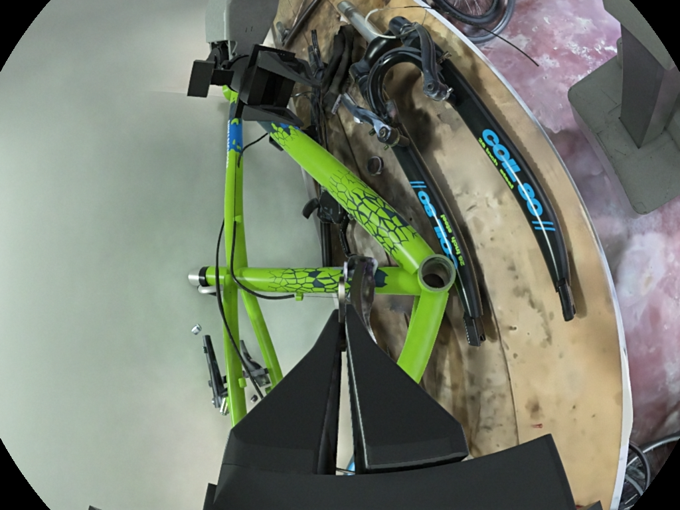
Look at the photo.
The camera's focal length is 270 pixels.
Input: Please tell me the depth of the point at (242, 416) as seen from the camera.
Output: That's 255 mm.
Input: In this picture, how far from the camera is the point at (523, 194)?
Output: About 214 mm from the camera.
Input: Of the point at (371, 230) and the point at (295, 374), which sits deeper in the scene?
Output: The point at (371, 230) is the more distant one.
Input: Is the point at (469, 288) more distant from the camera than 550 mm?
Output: nope
